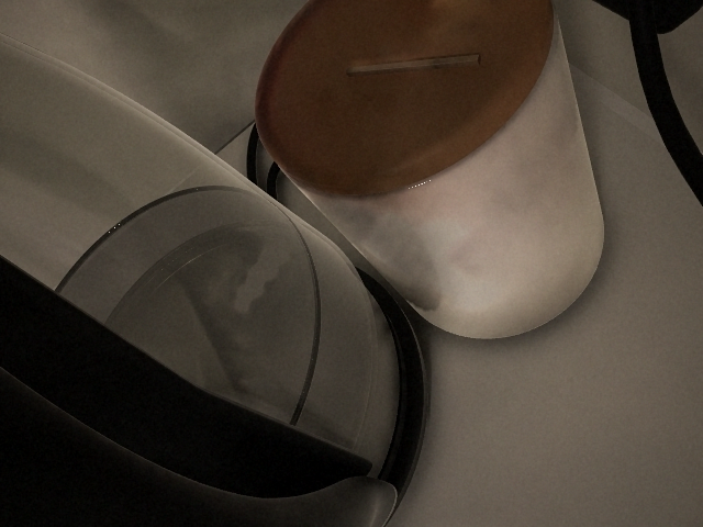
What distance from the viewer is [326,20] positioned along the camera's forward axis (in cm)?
20.0

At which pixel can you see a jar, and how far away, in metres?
(511, 258), 0.205 metres

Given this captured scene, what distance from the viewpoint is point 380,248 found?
0.20 metres

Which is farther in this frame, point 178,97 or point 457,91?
point 178,97

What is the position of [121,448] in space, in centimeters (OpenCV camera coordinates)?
(-3.2, 2.6, 8.2)

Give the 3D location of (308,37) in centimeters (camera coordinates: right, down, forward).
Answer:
(-1.5, -7.6, 20.1)

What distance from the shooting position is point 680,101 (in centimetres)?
24.3

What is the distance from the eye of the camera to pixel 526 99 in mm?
160

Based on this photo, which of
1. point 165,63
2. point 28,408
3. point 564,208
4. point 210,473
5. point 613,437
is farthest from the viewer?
point 165,63

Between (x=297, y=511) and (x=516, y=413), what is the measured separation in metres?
0.16

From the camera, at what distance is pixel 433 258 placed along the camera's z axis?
19.9cm

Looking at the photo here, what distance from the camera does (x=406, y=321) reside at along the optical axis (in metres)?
0.28

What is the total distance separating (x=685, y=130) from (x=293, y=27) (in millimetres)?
129

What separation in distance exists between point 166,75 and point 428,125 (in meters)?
0.26

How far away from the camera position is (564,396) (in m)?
0.24

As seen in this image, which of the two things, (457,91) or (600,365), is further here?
(600,365)

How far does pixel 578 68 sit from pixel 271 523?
0.28 meters

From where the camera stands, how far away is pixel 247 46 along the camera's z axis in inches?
14.80
